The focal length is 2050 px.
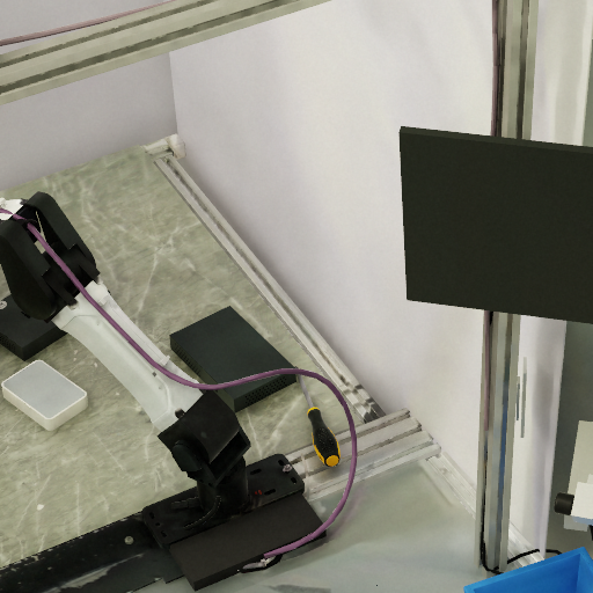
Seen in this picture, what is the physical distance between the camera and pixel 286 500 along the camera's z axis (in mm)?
2563

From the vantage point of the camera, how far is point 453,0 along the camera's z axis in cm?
221.0

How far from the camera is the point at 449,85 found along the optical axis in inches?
89.89

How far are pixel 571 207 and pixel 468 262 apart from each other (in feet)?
0.419

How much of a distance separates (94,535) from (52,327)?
375 mm

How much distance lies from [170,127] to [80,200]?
216mm

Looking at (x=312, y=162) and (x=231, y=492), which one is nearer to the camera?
(x=231, y=492)

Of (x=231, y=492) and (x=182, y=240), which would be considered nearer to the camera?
(x=231, y=492)

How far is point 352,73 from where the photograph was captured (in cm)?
250.4

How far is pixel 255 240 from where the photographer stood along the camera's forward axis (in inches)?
119.41

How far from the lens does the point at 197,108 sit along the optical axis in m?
3.072

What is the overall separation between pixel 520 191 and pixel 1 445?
980 mm

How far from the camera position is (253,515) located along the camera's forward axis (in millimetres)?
2546

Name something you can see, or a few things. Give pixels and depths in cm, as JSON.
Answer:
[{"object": "white rounded box", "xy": [52, 390], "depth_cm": 272.3}]

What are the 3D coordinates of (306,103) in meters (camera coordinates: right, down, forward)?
(0.013, -0.251, 2.669)

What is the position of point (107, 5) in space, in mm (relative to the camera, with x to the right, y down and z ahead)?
(-277, -426, 2998)

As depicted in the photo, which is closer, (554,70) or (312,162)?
(554,70)

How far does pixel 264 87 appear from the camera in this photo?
9.138ft
